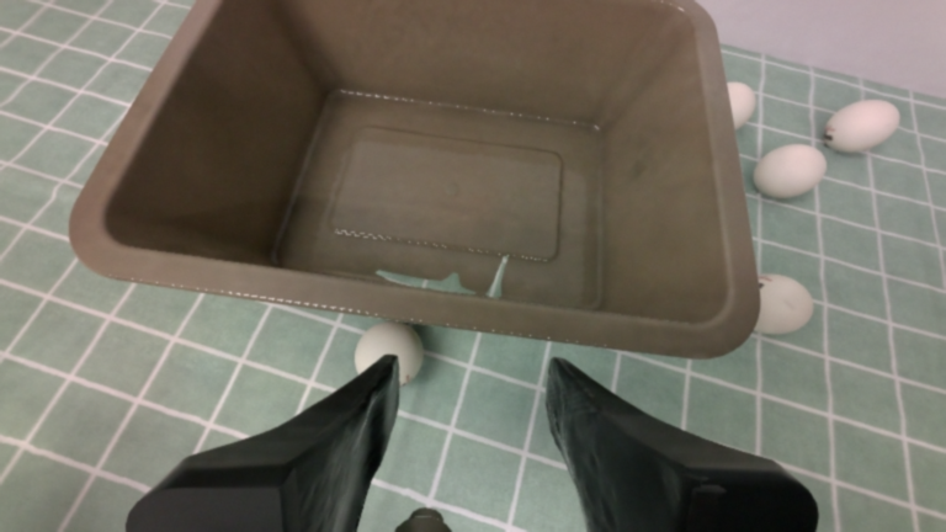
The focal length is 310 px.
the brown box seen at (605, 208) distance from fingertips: 7.2 in.
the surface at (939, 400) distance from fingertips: 13.2 in.
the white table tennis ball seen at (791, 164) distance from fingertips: 11.2 in.
